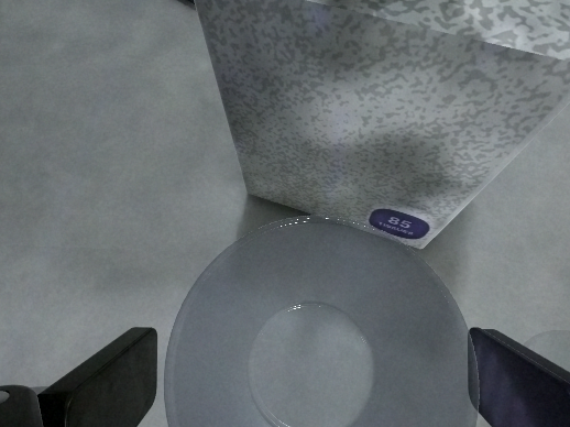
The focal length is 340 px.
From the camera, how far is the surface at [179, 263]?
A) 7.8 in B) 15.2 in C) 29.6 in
A) 7.8 in
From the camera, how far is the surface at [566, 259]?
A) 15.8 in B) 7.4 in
B) 7.4 in
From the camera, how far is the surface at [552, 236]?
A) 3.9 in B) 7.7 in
B) 7.7 in
